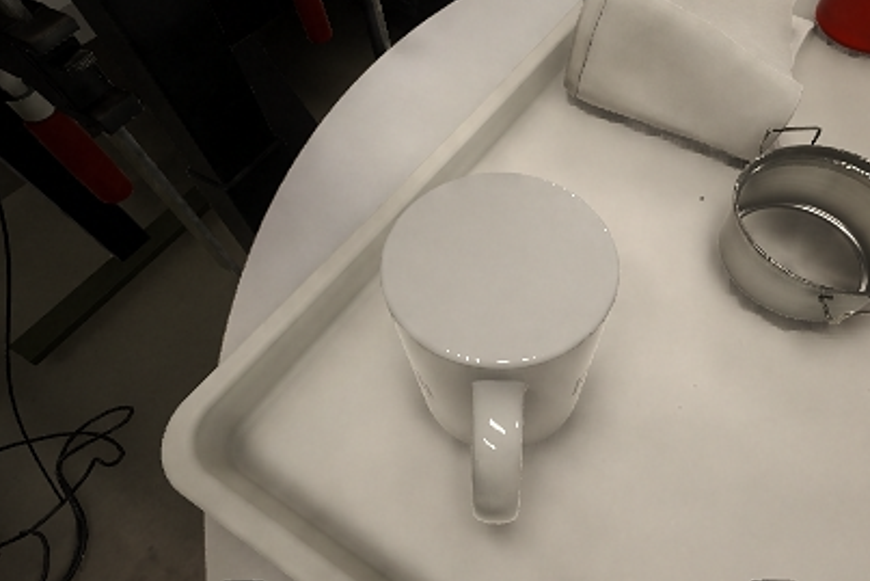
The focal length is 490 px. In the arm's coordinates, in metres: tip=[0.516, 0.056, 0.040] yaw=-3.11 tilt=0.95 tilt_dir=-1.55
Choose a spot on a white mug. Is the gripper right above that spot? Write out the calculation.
White mug: at (514, 361)
Where the gripper would land: (503, 575)
Gap right in the picture ≈ 0.003 m
Gap up in the picture ≈ 0.056 m
Picture right, in the arm's axes = (cos(yaw), sin(yaw)) = (cos(-3.11), sin(-3.11)) = (-1.000, -0.032)
Picture up, in the arm's axes = (-sin(yaw), cos(yaw)) = (0.032, -1.000)
Move = gap right × picture right + gap up × picture up = 0.003 × (-1.000, -0.032) + 0.056 × (0.032, -1.000) = (-0.001, -0.056) m
Goal = tip + move = (0.516, 0.056) + (-0.001, -0.056) = (0.515, 0.000) m
Length of the move = √((-0.001)² + (-0.056)²) = 0.056 m
Lined up (within 0.02 m)? 0.056 ≥ 0.02, so no
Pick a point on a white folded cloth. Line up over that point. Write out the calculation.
White folded cloth: at (629, 37)
Where the gripper would land: (503, 575)
Gap right in the picture ≈ 0.076 m
Gap up in the picture ≈ 0.293 m
Picture right, in the arm's axes = (cos(yaw), sin(yaw)) = (cos(-3.11), sin(-3.11)) = (-1.000, -0.032)
Picture up, in the arm's axes = (-sin(yaw), cos(yaw)) = (0.032, -1.000)
Move = gap right × picture right + gap up × picture up = 0.076 × (-1.000, -0.032) + 0.293 × (0.032, -1.000) = (-0.067, -0.295) m
Goal = tip + move = (0.516, 0.056) + (-0.067, -0.295) = (0.449, -0.239) m
Length of the move = √((-0.067)² + (-0.295)²) = 0.303 m
Lined up before moving (within 0.02 m)? 0.303 ≥ 0.02, so no
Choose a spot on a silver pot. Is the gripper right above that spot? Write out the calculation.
Silver pot: at (825, 264)
Where the gripper would land: (503, 575)
Gap right in the picture ≈ 0.186 m
Gap up in the picture ≈ 0.163 m
Picture right, in the arm's axes = (cos(yaw), sin(yaw)) = (cos(-3.11), sin(-3.11)) = (-1.000, -0.032)
Picture up, in the arm's axes = (-sin(yaw), cos(yaw)) = (0.032, -1.000)
Move = gap right × picture right + gap up × picture up = 0.186 × (-1.000, -0.032) + 0.163 × (0.032, -1.000) = (-0.181, -0.169) m
Goal = tip + move = (0.516, 0.056) + (-0.181, -0.169) = (0.335, -0.113) m
Length of the move = √((-0.181)² + (-0.169)²) = 0.248 m
Lined up (within 0.02 m)? 0.248 ≥ 0.02, so no
